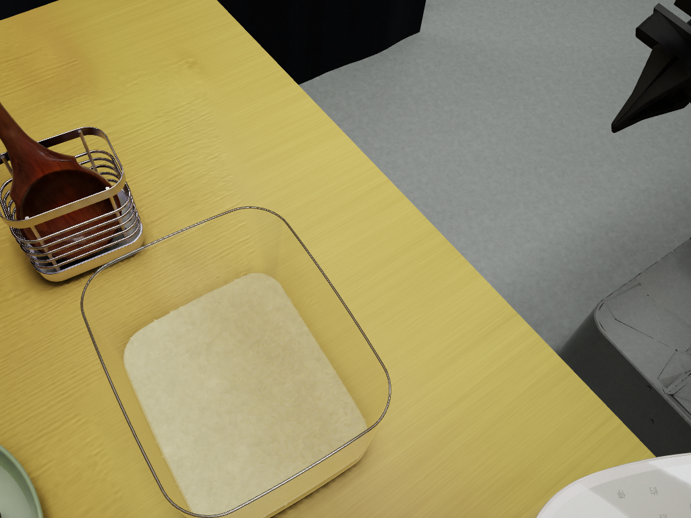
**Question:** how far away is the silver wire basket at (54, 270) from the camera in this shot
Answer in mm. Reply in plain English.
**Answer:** Depth: 573 millimetres.

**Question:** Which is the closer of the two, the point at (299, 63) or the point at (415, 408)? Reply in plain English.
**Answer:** The point at (415, 408), I think.

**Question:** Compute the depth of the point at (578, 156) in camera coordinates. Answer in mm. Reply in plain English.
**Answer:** The point at (578, 156) sits about 1705 millimetres away.

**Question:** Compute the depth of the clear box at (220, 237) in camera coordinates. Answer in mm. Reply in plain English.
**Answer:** 509 millimetres from the camera.

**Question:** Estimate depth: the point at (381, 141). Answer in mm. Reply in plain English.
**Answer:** About 1685 millimetres.

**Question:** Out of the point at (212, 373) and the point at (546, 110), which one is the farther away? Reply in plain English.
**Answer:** Farther: the point at (546, 110)

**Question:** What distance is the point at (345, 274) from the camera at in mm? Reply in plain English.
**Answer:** 605 millimetres, roughly.

